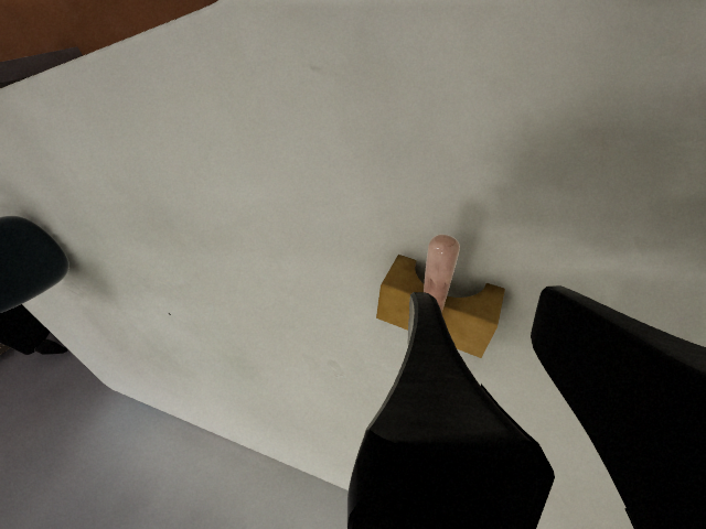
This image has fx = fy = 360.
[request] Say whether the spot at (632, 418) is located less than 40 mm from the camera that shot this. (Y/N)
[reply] N
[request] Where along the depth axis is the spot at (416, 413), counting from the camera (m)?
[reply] Approximately 0.053 m.
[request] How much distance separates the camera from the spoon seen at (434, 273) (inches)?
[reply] It's about 5.9 in away.
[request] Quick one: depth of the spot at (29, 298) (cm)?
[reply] It's 39.6 cm away.
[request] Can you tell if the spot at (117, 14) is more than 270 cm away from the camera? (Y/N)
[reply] N
